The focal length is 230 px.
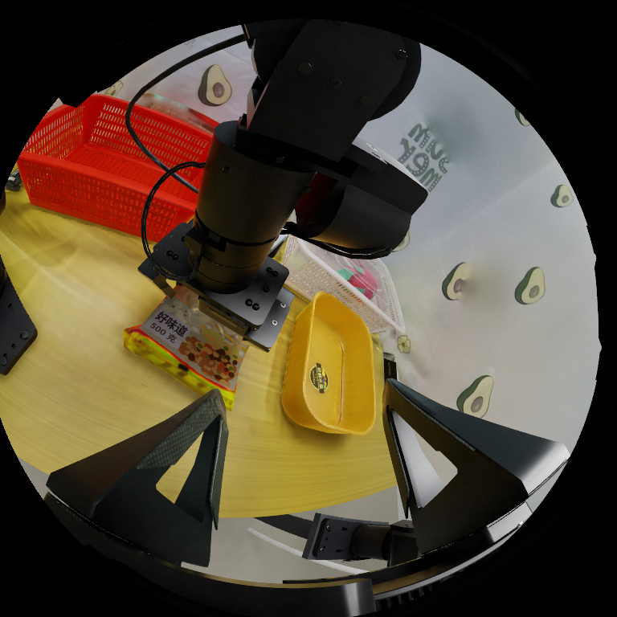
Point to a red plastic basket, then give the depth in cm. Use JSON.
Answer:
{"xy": [105, 181], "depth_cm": 13.1}

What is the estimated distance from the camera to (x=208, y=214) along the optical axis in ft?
0.326

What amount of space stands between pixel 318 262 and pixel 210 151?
26.6 cm

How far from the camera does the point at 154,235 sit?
25.0 centimetres

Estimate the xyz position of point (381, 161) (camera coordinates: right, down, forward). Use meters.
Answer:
(0.034, -0.068, 0.086)

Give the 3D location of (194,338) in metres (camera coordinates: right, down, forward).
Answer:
(-0.113, 0.030, 0.203)

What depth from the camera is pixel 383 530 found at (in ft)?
0.683

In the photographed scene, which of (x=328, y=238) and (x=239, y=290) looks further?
(x=239, y=290)

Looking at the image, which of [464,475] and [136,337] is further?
[136,337]

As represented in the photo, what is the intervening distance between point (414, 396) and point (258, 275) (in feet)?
0.478

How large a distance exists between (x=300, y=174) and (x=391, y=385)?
0.098 meters

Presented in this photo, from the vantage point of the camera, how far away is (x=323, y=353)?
407 mm

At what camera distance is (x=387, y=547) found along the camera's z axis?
0.178 meters

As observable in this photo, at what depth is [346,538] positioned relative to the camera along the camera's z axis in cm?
21.4

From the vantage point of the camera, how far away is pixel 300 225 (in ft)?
0.473

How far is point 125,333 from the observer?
0.169 metres

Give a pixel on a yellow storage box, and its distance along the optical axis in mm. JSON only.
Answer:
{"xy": [349, 367], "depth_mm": 419}

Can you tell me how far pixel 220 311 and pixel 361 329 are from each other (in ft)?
1.086

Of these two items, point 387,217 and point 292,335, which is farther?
point 292,335
